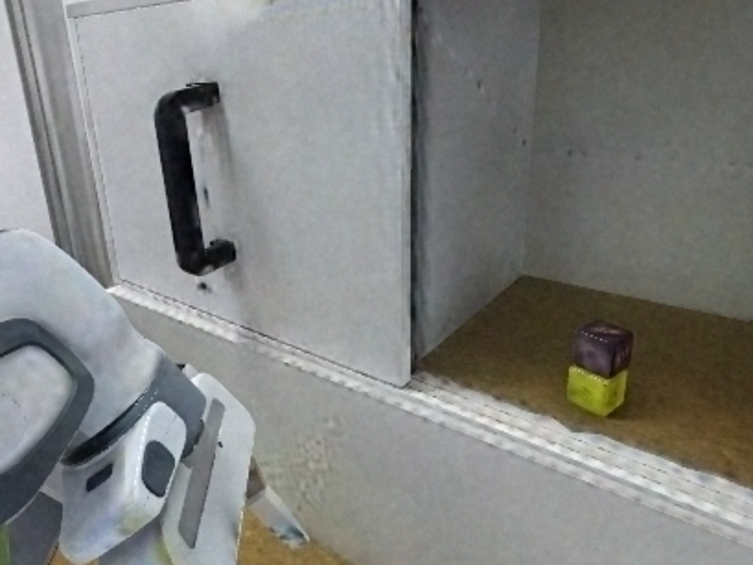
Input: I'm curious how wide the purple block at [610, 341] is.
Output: about 1.9 inches
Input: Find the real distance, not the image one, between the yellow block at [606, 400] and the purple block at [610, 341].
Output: about 2.1 inches
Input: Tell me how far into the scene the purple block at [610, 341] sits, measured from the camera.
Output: about 17.7 inches
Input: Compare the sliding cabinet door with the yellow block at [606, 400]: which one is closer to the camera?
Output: the yellow block
